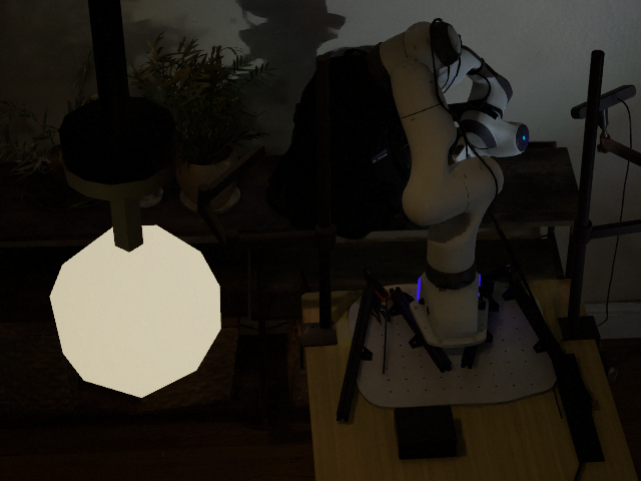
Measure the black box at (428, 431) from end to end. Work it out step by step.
Physical size ≈ 12.9 cm
Edges: (395, 434), (455, 430)
Size in pixels = √((455 − 395)² + (434 − 430)²) = 60 px
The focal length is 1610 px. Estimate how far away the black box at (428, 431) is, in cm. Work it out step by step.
Depth = focal length × physical size / size in pixels = 1610 × 12.9 / 60 = 346.1 cm
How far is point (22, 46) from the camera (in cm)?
438.1
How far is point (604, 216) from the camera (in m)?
4.84
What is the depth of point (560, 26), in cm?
442.7
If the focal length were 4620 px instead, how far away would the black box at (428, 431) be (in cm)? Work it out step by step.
Depth = focal length × physical size / size in pixels = 4620 × 12.9 / 60 = 993.3 cm
